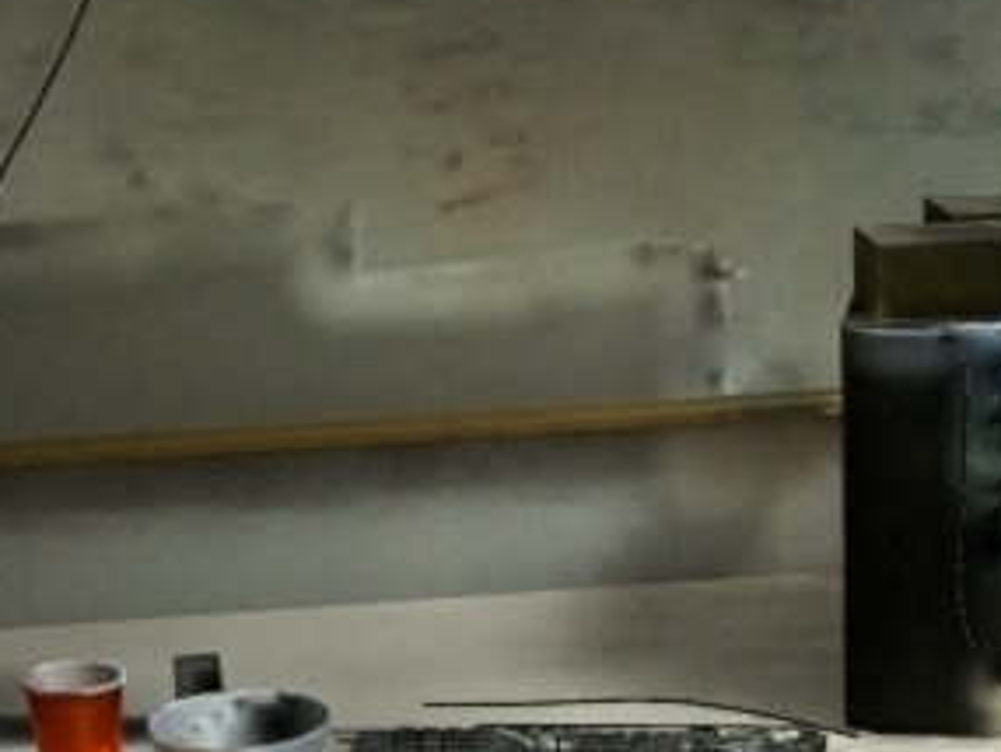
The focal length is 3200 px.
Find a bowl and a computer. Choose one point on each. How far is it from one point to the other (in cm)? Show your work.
Bowl: at (194, 746), depth ≈ 312.3 cm
Computer: at (915, 393), depth ≈ 310.7 cm
Difference across the image ≈ 78.3 cm
Depth difference = 312.3 - 310.7 = 1.6 cm
Distance = √(difference across the image² + depth difference²) = √(78.3² + 1.6²) = 78.3 cm
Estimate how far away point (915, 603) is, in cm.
318.4
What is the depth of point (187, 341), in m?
3.53
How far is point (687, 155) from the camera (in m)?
3.60
